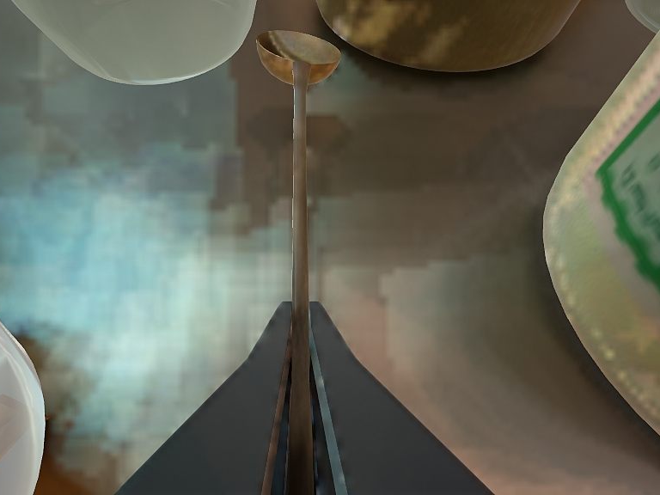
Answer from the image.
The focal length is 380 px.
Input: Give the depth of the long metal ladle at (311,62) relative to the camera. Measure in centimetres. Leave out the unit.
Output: 17.3
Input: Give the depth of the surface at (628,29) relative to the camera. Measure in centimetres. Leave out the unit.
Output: 25.9
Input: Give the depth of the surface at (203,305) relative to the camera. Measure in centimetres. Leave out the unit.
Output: 14.2
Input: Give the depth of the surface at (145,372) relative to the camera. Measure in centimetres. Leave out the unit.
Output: 12.8
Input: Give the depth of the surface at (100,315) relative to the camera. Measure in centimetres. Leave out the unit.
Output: 13.6
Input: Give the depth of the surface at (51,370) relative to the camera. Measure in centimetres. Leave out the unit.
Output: 12.5
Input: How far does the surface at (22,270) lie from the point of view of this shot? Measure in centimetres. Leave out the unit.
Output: 14.3
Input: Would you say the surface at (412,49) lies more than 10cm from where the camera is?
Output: yep
